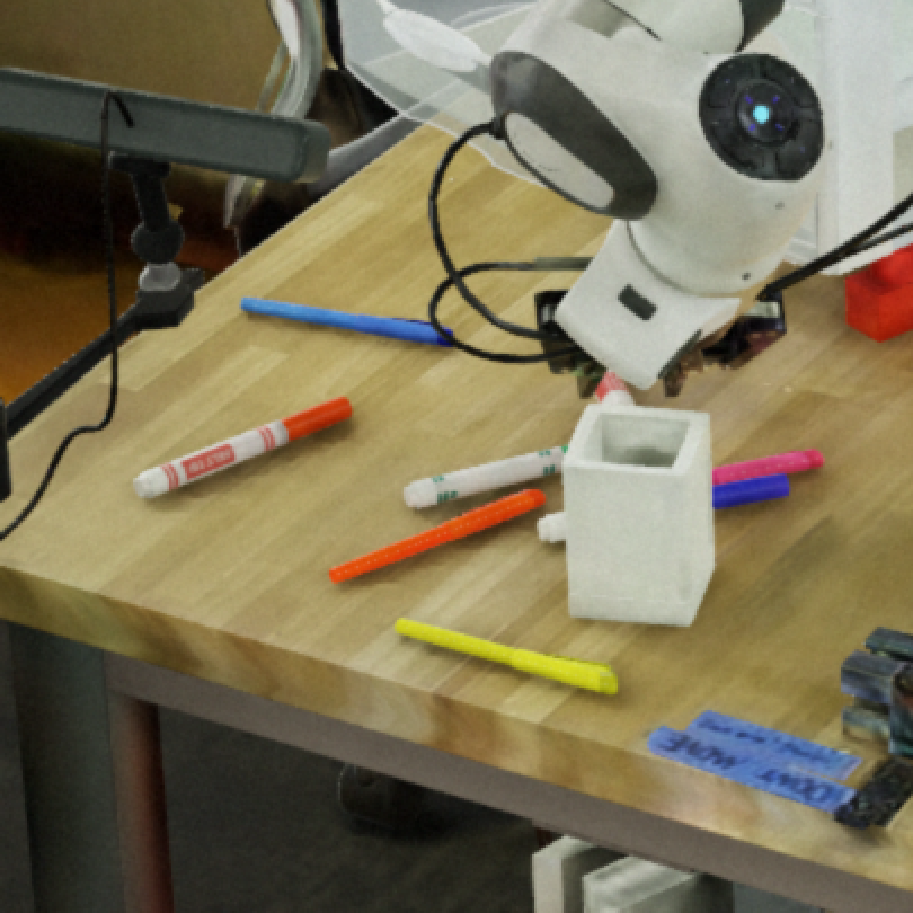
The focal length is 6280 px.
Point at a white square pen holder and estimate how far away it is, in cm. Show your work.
Position in the image: (616, 551)
Edge pixels: (634, 406), (641, 621)
Span in the image = sqrt((641 - 634)^2 + (621 - 406)^2) = 215 px
Physical span ≈ 11.6 cm
Distance from the camera = focal length * physical span / span in the image = 6280 * 11.6 / 215 = 338.8 cm
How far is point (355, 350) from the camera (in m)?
3.632
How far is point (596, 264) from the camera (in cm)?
330.4
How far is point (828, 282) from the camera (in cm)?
369.5
